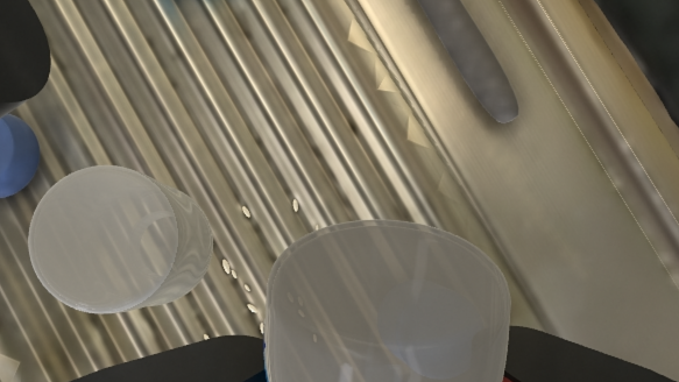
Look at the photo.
**Question:** Which is closer to where the photo was taken from, the spot at pixel x=223, y=248 or the translucent container seen at x=98, y=216?
**Answer:** the translucent container seen at x=98, y=216

**Question:** How far is the clear plastic bottle seen at x=423, y=351 to the spot at pixel x=242, y=337 in mm?
**Answer:** 73 mm

**Question:** Which one is deeper in the image, the spot at pixel x=141, y=30 or the clear plastic bottle seen at x=423, y=351?
**Answer:** the spot at pixel x=141, y=30

**Question:** please estimate depth for the spot at pixel x=156, y=330
Measure in mm.
**Answer:** 331 mm

**Question:** what is distance between the spot at pixel x=156, y=330 and the translucent container seen at x=98, y=216
Measure in mm.
**Answer:** 119 mm

**Question:** Which sits further from the lens, the spot at pixel x=363, y=89 or the spot at pixel x=242, y=337?
**Answer:** the spot at pixel x=363, y=89

**Question:** i need the depth for the spot at pixel x=547, y=355
Measure in mm.
**Answer:** 176 mm

**Question:** What's the depth to the spot at pixel x=472, y=231 in mm?
**Answer:** 341 mm

